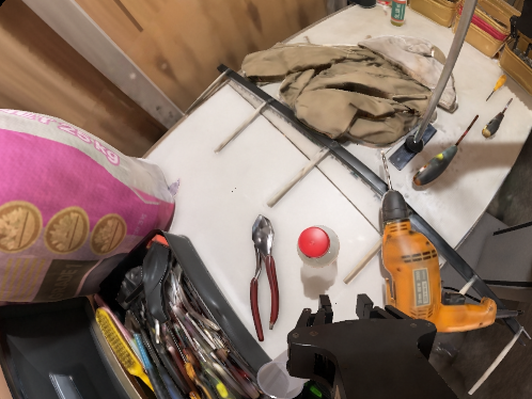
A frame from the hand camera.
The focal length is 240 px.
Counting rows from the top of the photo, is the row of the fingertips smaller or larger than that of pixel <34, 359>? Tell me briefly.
The row number is smaller for the fingertips.
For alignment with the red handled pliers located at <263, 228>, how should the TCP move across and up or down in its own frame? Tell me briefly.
Translate 9.0 cm to the left and 3.7 cm up.
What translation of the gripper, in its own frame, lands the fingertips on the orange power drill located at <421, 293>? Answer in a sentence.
It's 13.6 cm to the right, 4.3 cm down and 10.1 cm forward.
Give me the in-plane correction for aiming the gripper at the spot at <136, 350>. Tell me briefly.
Correction is 32.9 cm to the left and 19.2 cm down.
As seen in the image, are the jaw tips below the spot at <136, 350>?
No.
